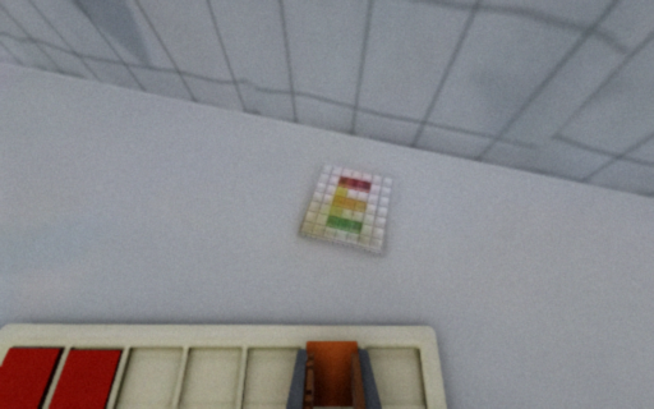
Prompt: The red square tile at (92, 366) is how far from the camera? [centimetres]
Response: 12.4 centimetres

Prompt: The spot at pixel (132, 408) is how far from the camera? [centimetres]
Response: 12.1 centimetres

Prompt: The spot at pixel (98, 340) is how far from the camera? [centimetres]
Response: 13.0 centimetres

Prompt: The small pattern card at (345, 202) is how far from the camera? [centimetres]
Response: 16.6 centimetres

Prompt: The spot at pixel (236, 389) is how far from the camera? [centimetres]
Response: 12.2 centimetres

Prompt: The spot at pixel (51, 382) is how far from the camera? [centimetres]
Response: 12.4 centimetres

